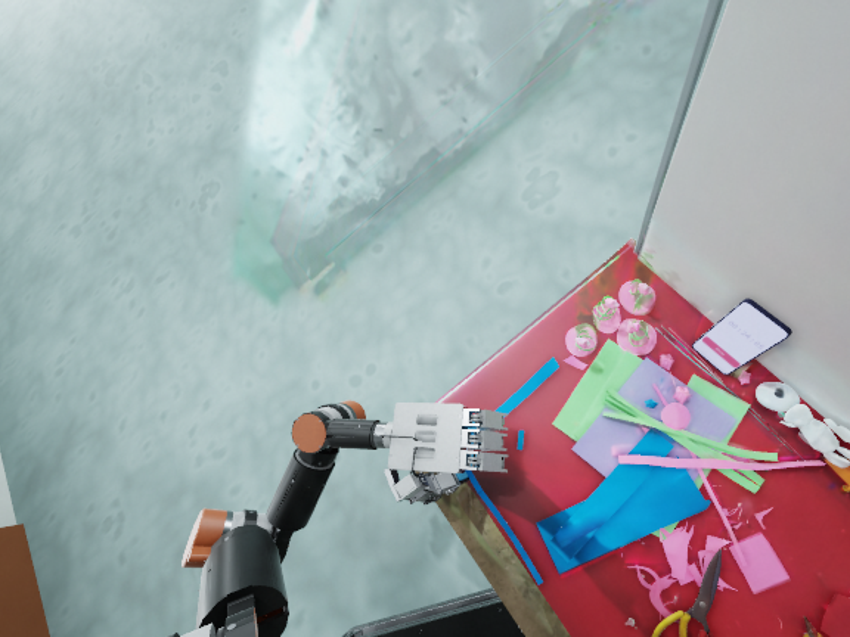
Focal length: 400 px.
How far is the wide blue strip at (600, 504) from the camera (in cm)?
66.0
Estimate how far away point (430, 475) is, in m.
0.670
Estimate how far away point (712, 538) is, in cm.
62.0
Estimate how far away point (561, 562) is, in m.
0.662
